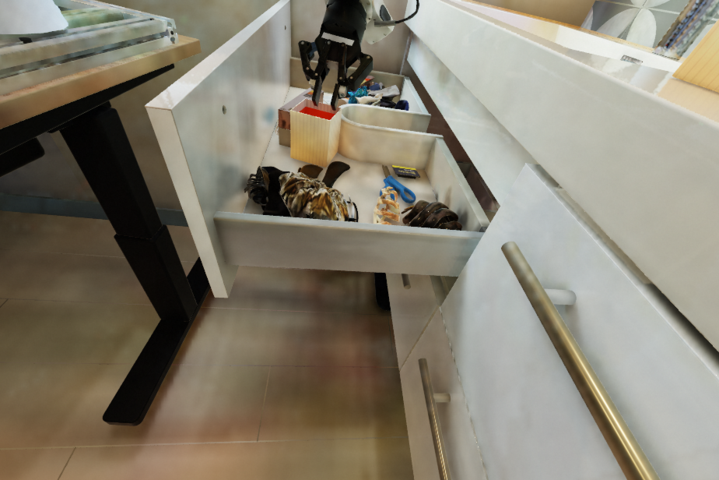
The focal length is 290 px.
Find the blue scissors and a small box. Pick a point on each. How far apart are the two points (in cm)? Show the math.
Blue scissors: pixel (401, 187), depth ≈ 53.0 cm
Small box: pixel (317, 129), depth ≈ 50.5 cm
Offset across the image ≈ 17.7 cm
Depth offset = 53.0 - 50.5 = 2.5 cm
Distance = sqrt(offset across the image^2 + depth offset^2) = sqrt(17.7^2 + 2.5^2) = 17.9 cm
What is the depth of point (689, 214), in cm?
14.3
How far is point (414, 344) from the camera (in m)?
0.52
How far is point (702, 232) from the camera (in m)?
0.14
